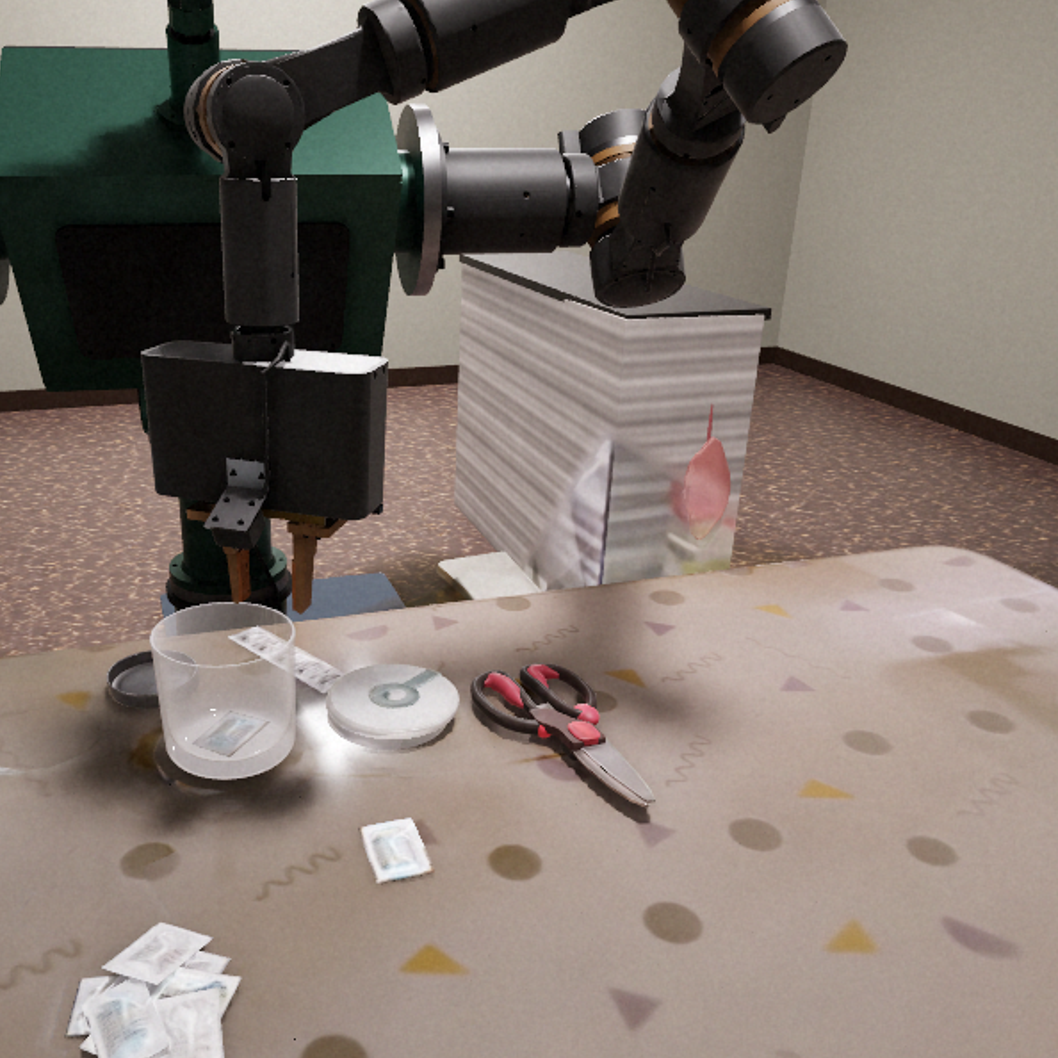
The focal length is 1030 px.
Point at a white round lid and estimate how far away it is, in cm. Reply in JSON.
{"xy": [403, 713], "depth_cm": 75.4}
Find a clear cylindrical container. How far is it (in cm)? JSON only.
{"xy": [228, 697], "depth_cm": 67.4}
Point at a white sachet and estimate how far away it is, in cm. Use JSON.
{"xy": [401, 850], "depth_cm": 63.2}
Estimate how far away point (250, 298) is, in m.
0.572
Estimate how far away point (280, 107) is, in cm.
54.8
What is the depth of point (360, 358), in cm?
60.2
